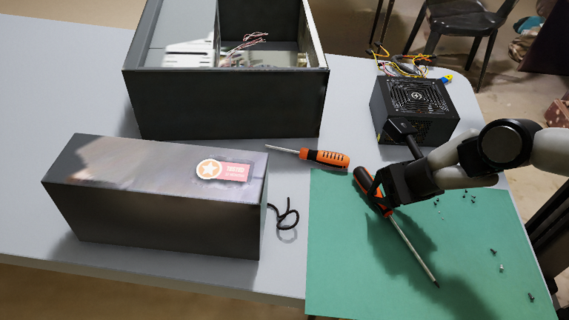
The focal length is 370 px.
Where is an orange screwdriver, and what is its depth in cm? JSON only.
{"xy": [330, 161], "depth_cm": 73.9}
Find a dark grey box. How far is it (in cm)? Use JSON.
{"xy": [95, 201], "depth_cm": 51.8}
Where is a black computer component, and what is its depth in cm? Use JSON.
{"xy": [415, 90], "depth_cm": 81.4}
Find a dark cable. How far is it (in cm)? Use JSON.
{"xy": [284, 215], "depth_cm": 64.8}
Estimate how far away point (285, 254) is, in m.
0.617
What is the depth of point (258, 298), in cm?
58.5
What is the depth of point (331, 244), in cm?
63.4
